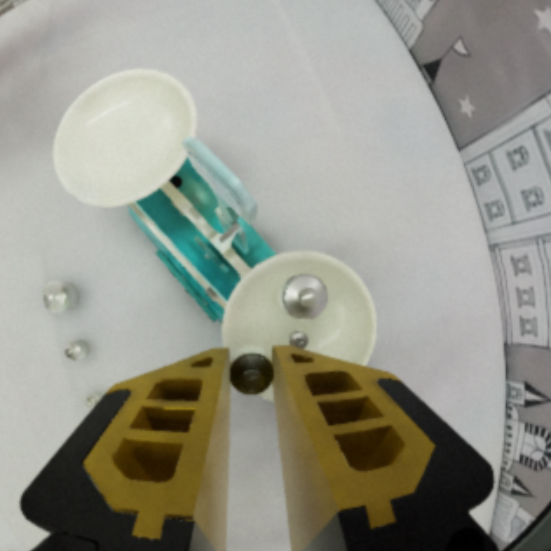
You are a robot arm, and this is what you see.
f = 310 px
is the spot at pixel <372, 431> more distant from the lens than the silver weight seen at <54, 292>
no
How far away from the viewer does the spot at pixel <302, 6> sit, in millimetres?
234 millimetres, roughly.
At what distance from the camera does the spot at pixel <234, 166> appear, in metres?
Depth: 0.220 metres.
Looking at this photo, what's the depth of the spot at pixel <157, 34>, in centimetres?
That's 21.9 centimetres.
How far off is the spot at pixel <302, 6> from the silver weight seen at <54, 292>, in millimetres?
About 350 millimetres.
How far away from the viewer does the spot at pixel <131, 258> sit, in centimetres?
The depth is 21.0 centimetres.
